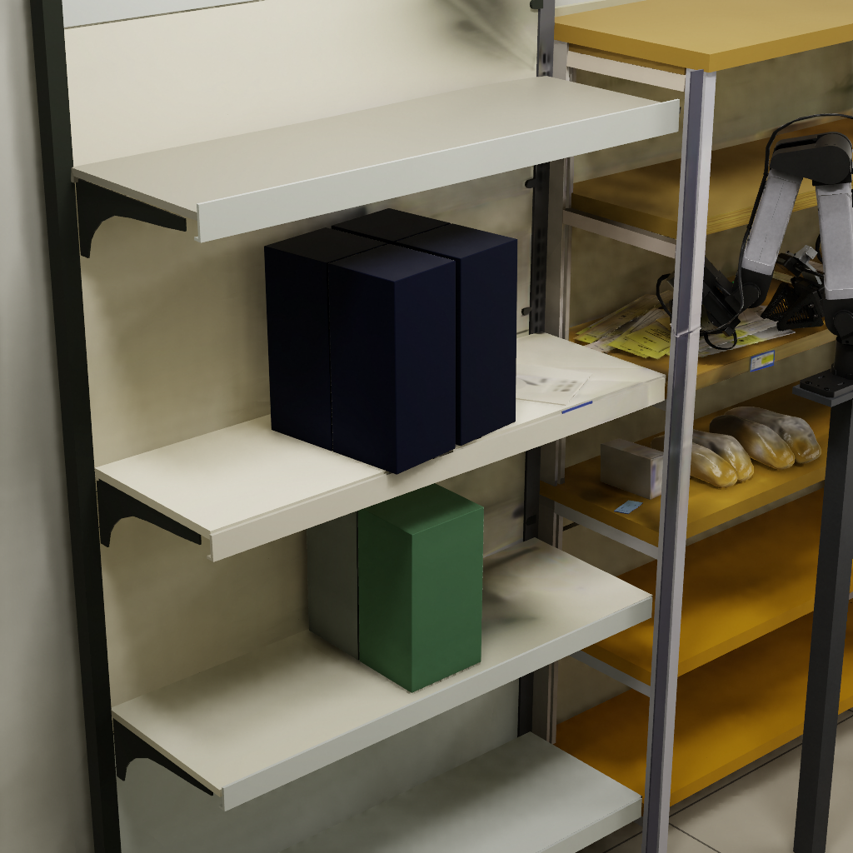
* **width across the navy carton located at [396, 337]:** 0.18 m
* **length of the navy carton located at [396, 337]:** 0.34 m
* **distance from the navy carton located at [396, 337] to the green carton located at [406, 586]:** 0.45 m
